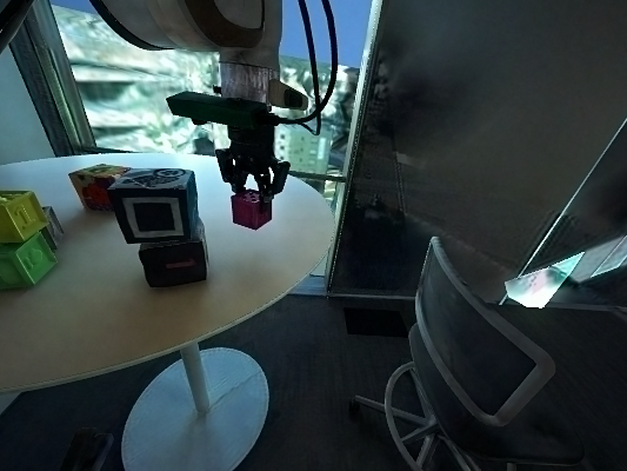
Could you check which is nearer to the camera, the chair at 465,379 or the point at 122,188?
the point at 122,188
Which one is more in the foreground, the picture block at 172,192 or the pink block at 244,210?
the picture block
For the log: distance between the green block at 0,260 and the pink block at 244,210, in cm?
30.8 cm
